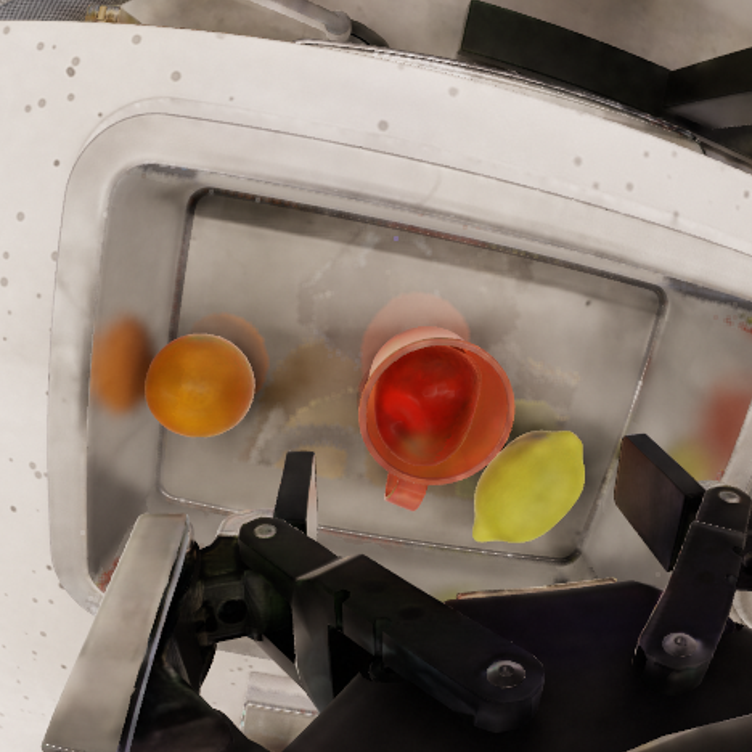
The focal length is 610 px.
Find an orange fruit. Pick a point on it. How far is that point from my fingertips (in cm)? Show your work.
Where the fingertips would meet: pixel (465, 450), depth ≈ 16.8 cm
Orange fruit: pixel (217, 396), depth ≈ 21.9 cm
Ahead = object depth − fingertip depth = 21.9 − 16.8 = 5.1 cm
Right of the fingertips ≈ -8.0 cm
Down from the fingertips ≈ -1.2 cm
Total distance = √(ahead² + right² + down²) = √(5.1² + (-8.0)² + (-1.2)²) = 9.6 cm
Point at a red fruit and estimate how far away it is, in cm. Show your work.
Position in the image: (412, 423)
Edge pixels: (374, 405), (477, 405)
Size in pixels = 477 − 374 = 103 px
Real size ≈ 3.6 cm
Distance from the camera = focal length × real size ÷ size in pixels = 610 × 3.6 ÷ 103 = 21.3 cm
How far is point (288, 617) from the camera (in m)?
0.113
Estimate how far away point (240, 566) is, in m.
0.109
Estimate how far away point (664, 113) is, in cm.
62.6
